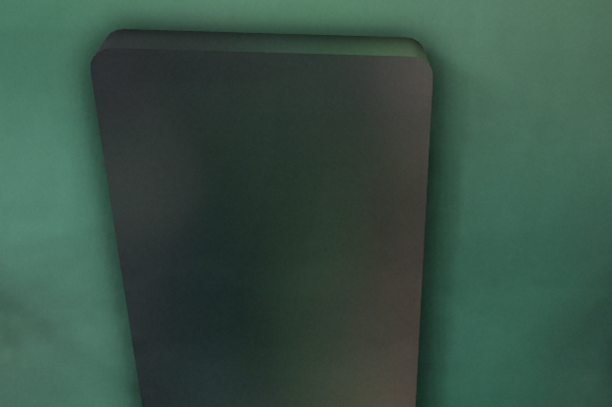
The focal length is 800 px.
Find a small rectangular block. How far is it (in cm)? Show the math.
Position in the image: (305, 266)
Endpoints: (115, 238), (424, 238)
Apparent size = 424 - 115 = 309 px
Physical size: about 3.0 cm
Distance = focal length * physical size / apparent size = 800 * 3.0 / 309 = 7.8 cm
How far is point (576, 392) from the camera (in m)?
0.093
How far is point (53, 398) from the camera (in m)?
0.093
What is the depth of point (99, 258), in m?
0.084
